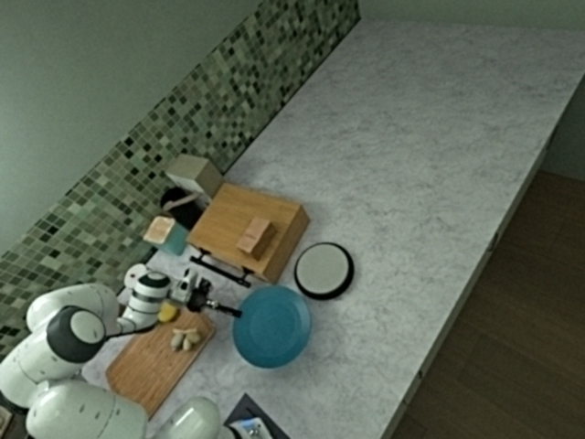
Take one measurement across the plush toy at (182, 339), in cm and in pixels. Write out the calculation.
Physical size ≈ 11.1 cm
Edge pixels: (171, 339), (200, 339)
Size in the image = 200 - 171 = 29 px
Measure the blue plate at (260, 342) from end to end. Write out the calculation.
Physical size ≈ 25.6 cm
Edge pixels: (271, 285), (271, 368)
Size in the image = 368 - 285 = 83 px
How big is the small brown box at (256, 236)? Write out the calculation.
Physical size ≈ 14.7 cm
Edge pixels: (245, 255), (267, 220)
Size in the image = √((267 - 245)² + (255 - 220)²) = 41 px
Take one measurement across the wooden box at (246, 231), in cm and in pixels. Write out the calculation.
Physical size ≈ 36.3 cm
Edge pixels: (224, 276), (266, 194)
Size in the image = √((266 - 224)² + (276 - 194)²) = 92 px
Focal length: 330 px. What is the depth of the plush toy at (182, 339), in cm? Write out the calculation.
Distance from the camera = focal length · physical size / size in the image = 330 · 11.1 / 29 = 126.3 cm
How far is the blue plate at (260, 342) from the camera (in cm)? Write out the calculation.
Distance from the camera = focal length · physical size / size in the image = 330 · 25.6 / 83 = 101.8 cm
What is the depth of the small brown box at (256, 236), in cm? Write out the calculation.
Distance from the camera = focal length · physical size / size in the image = 330 · 14.7 / 41 = 118.3 cm
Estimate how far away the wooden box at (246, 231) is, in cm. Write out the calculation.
Distance from the camera = focal length · physical size / size in the image = 330 · 36.3 / 92 = 130.2 cm
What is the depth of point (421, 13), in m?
1.746
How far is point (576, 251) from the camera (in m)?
1.772
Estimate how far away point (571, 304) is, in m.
1.659
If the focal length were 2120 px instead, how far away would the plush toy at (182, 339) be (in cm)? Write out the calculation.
Distance from the camera = focal length · physical size / size in the image = 2120 · 11.1 / 29 = 811.4 cm
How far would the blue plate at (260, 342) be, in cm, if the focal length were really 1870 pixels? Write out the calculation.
Distance from the camera = focal length · physical size / size in the image = 1870 · 25.6 / 83 = 576.8 cm
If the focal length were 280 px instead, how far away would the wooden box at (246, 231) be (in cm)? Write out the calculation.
Distance from the camera = focal length · physical size / size in the image = 280 · 36.3 / 92 = 110.5 cm
